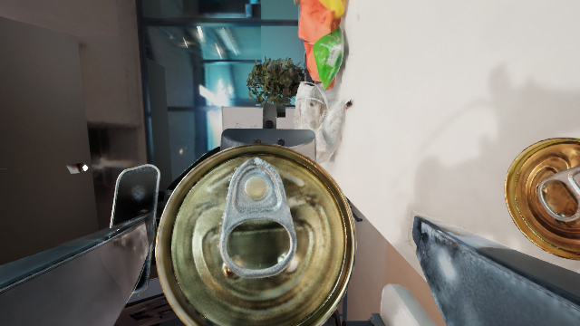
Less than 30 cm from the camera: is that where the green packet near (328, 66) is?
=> No.
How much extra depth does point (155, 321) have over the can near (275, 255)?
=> 25.9 cm.
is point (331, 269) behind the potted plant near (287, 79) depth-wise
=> No.
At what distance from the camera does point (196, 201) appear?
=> 7.3 cm.
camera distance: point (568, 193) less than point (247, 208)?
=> No.
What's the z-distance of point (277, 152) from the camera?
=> 7.7 cm.
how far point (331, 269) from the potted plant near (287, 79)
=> 89.7 cm.
